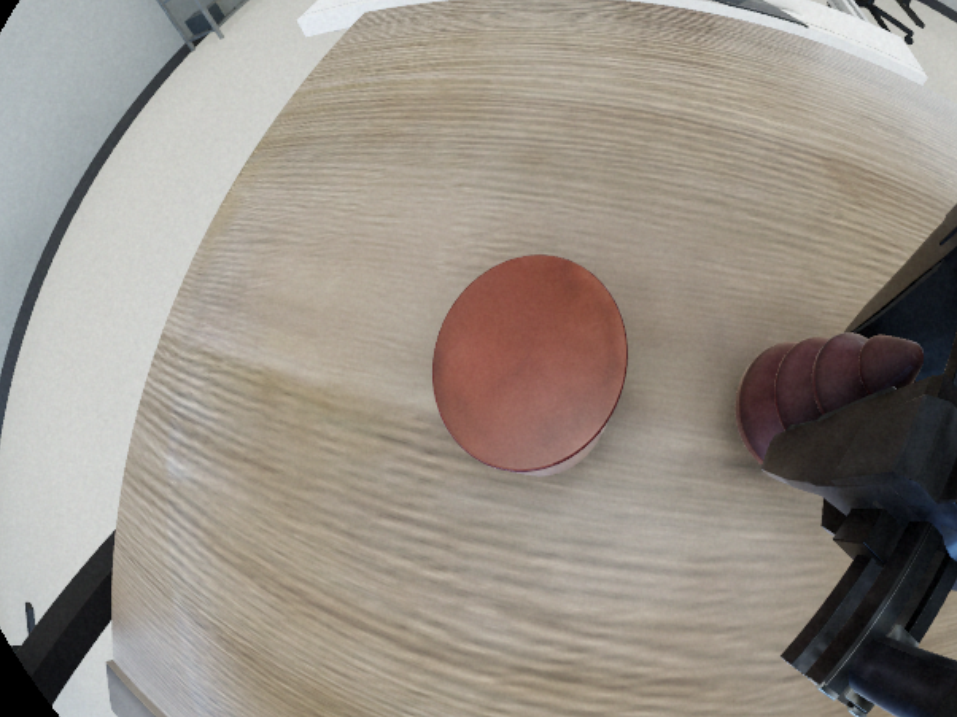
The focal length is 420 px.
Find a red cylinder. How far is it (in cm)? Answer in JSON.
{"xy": [512, 356], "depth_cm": 7.5}
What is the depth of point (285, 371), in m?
0.123
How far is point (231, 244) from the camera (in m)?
0.147
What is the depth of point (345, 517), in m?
0.105
